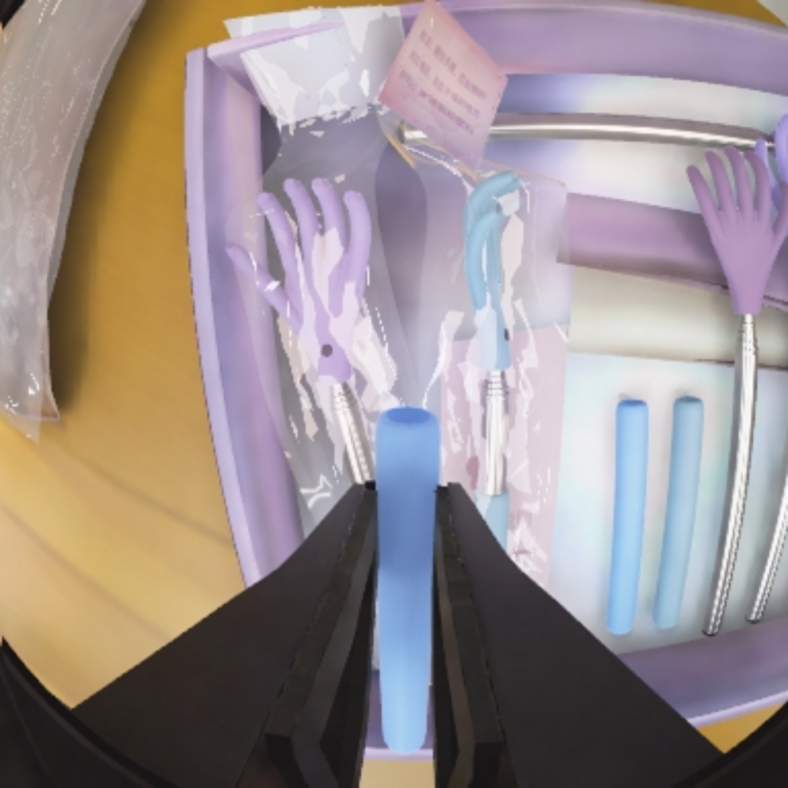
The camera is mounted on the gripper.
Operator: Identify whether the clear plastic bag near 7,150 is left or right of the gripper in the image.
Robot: left
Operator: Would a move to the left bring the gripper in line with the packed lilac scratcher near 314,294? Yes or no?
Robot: yes
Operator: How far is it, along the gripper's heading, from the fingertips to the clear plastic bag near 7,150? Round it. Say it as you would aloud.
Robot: eleven centimetres
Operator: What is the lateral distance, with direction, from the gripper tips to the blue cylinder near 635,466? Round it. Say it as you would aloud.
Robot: right by eight centimetres
